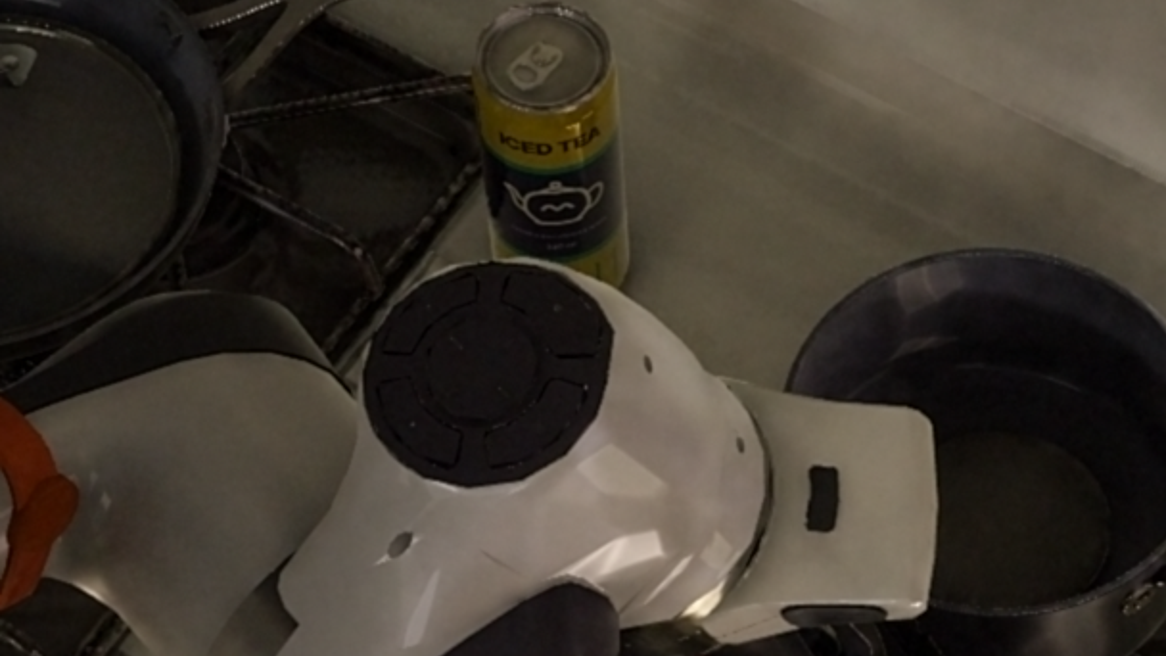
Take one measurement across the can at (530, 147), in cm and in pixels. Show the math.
Physical size ≈ 5.6 cm
Opposite edges: (479, 151), (621, 142)
Size in the image = √((621 - 479)² + (151 - 142)²) = 142 px
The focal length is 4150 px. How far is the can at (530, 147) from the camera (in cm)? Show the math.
Distance from the camera = focal length × physical size / size in the image = 4150 × 5.6 / 142 = 163.7 cm
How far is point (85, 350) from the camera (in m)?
1.21
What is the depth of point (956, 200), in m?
1.76
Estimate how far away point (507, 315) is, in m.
1.16
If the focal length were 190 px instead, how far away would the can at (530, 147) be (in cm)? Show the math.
Distance from the camera = focal length × physical size / size in the image = 190 × 5.6 / 142 = 7.5 cm
